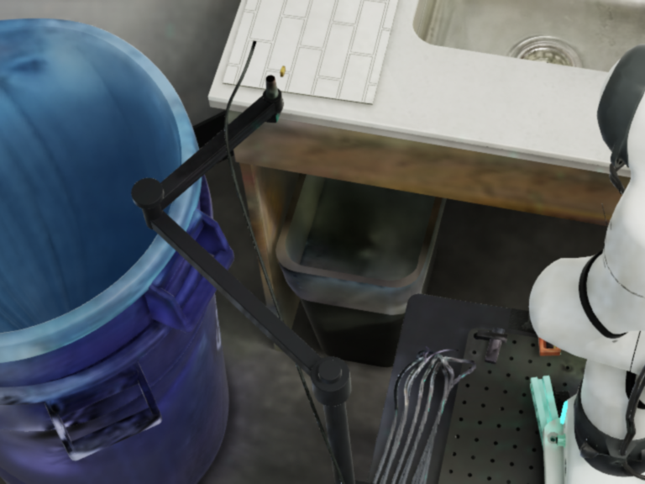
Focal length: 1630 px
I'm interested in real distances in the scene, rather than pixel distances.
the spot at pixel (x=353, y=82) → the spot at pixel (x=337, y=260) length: 2 feet
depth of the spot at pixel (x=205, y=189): 8 feet
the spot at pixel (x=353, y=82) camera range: 8 feet
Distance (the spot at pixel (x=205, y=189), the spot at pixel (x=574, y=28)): 2 feet
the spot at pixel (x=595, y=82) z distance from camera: 8 feet
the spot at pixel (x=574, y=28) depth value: 8 feet
